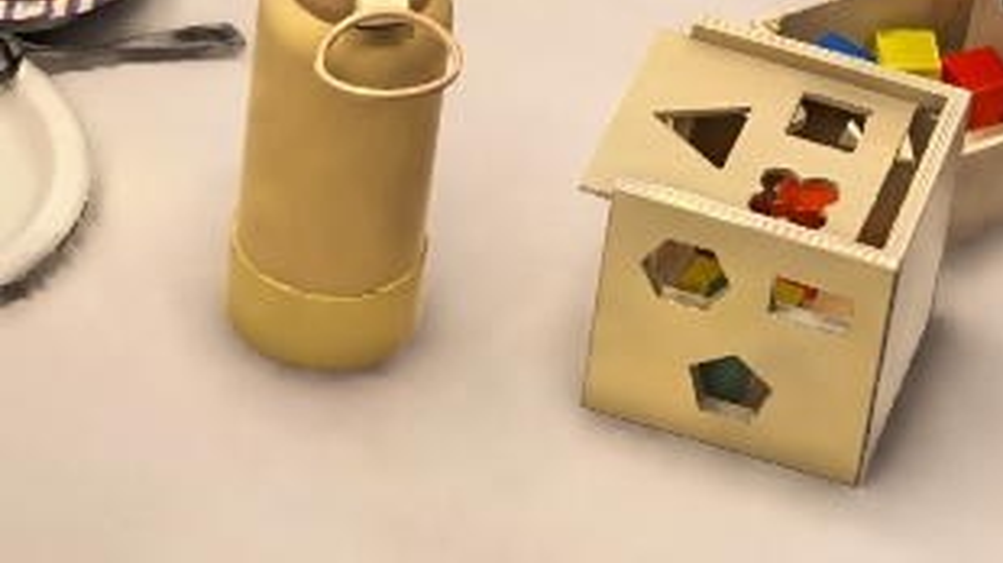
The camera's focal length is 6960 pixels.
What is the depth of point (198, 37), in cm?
348.2
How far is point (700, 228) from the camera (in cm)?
323.8
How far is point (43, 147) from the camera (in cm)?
339.6
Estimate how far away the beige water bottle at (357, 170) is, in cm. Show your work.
Actual span ≈ 8.9 cm
Edge pixels: (243, 156), (432, 180)
Span in pixels = √((432 − 243)² + (180 − 156)²) = 191 px
Depth = focal length × actual span ÷ span in pixels = 6960 × 8.9 ÷ 191 = 324.3 cm
